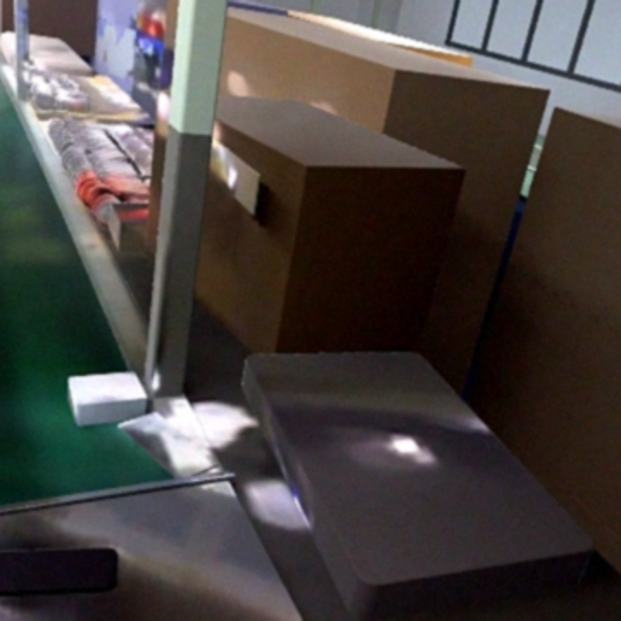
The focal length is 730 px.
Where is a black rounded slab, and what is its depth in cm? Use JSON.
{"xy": [16, 573], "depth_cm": 72.4}
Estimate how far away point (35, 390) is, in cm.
105.9
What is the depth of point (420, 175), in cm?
122.2
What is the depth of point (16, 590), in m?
0.707
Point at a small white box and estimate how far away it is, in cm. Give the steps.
Position in the image: (95, 394)
Edges: (69, 402), (146, 393)
Size in the image = √((146 − 69)² + (402 − 393)²) = 78 px
True size ≈ 10.4 cm
Distance from the camera = focal length × true size ÷ size in the image = 730 × 10.4 ÷ 78 = 97.3 cm
